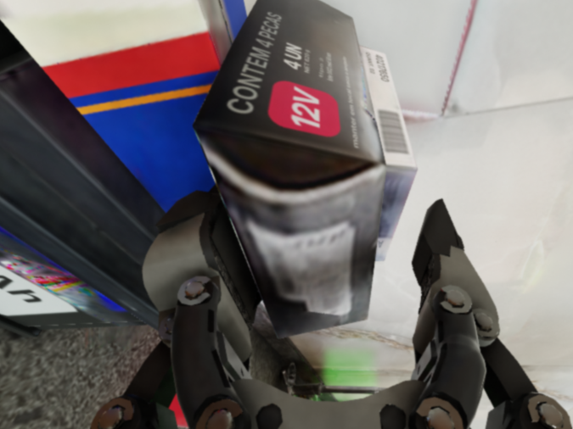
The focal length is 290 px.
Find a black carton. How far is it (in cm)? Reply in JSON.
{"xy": [283, 186], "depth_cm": 8.2}
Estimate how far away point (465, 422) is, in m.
0.056
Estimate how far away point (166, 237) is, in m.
0.082
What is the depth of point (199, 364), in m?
0.061
